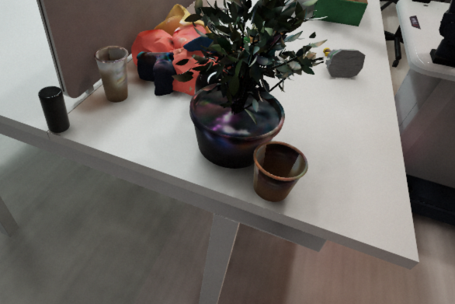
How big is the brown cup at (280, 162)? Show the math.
True size ≈ 10.1 cm
Endpoints: (280, 141), (280, 201)
Size in the image = 201 − 141 = 60 px
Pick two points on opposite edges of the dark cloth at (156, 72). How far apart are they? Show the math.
True size ≈ 10.5 cm
Endpoints: (156, 52), (156, 95)
Size in the image = 95 − 52 = 43 px
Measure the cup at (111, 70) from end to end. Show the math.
True size ≈ 12.6 cm
Endpoints: (111, 45), (111, 101)
Size in the image = 101 − 45 = 56 px
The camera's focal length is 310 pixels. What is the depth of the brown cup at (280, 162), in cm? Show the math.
Depth = focal length × true size ÷ size in the image = 310 × 10.1 ÷ 60 = 52.2 cm
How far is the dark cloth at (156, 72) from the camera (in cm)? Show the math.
Depth = focal length × true size ÷ size in the image = 310 × 10.5 ÷ 43 = 75.7 cm
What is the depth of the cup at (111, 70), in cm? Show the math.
Depth = focal length × true size ÷ size in the image = 310 × 12.6 ÷ 56 = 69.8 cm
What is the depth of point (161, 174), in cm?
57.5
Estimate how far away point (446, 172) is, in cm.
132.9
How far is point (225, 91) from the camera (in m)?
0.526
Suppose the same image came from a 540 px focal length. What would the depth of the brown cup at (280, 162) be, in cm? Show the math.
Depth = focal length × true size ÷ size in the image = 540 × 10.1 ÷ 60 = 90.9 cm
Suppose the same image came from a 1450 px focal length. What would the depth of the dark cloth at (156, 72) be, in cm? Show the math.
Depth = focal length × true size ÷ size in the image = 1450 × 10.5 ÷ 43 = 354.1 cm
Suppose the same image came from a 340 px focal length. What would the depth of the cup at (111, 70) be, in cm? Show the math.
Depth = focal length × true size ÷ size in the image = 340 × 12.6 ÷ 56 = 76.5 cm
